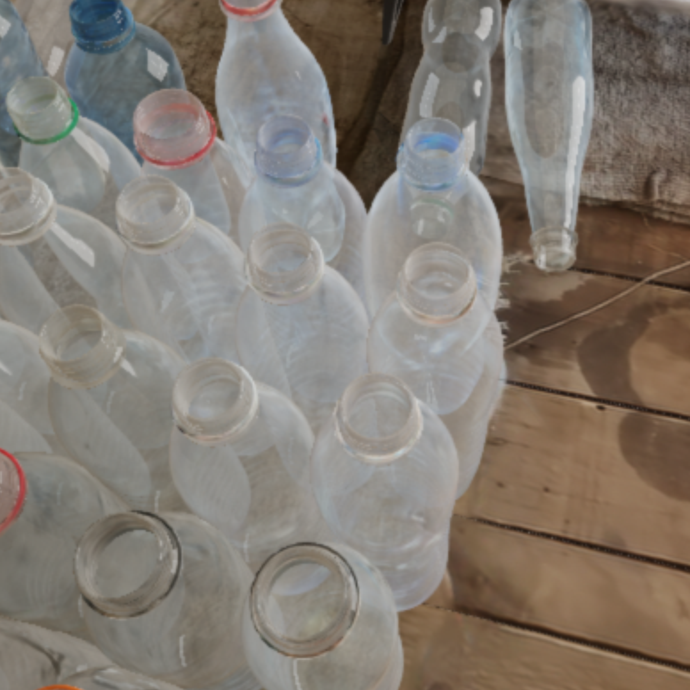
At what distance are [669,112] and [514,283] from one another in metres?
0.197

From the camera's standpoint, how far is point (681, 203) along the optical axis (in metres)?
0.578

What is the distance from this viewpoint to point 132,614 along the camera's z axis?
29.3 cm

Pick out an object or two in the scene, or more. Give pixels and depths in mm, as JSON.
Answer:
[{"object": "standing bottle", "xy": [171, 580], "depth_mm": 300}]

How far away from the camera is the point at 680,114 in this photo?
0.615 m

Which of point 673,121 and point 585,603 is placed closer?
point 585,603

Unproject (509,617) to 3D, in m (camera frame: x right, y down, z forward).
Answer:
(0.092, 0.152, 0.465)

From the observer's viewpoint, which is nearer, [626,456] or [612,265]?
[626,456]

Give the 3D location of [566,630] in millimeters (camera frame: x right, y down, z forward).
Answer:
(122, 157, 459)

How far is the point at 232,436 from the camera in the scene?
298 millimetres

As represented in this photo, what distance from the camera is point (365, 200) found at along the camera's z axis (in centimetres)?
60.4

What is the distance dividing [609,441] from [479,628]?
13.8 cm

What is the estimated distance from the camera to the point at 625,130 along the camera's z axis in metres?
0.612

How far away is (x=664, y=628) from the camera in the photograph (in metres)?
0.455

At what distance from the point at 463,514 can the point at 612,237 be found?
0.227 m

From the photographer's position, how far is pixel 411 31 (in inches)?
26.68

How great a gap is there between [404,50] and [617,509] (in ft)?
1.310

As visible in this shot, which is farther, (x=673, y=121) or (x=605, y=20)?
(x=605, y=20)
